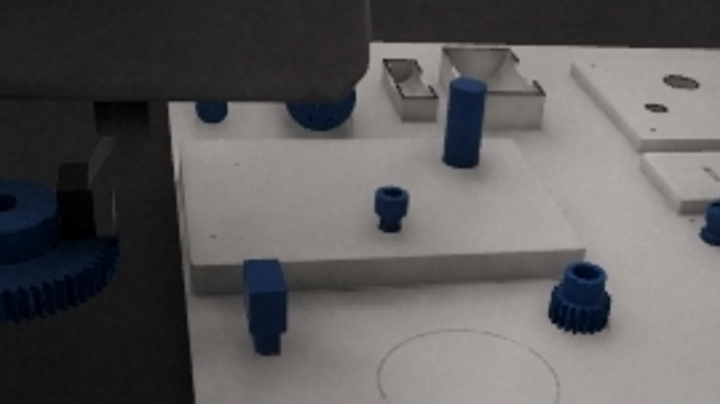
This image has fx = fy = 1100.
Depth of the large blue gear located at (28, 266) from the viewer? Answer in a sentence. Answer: In this image, the depth of the large blue gear located at (28, 266) is roughly 32.3 cm.
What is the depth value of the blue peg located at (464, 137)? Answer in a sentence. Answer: The estimated depth of the blue peg located at (464, 137) from the camera is 47.9 cm.
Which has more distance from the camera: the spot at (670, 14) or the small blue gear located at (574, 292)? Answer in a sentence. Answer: Between the spot at (670, 14) and the small blue gear located at (574, 292), the one that lies farther from the camera is the spot at (670, 14).
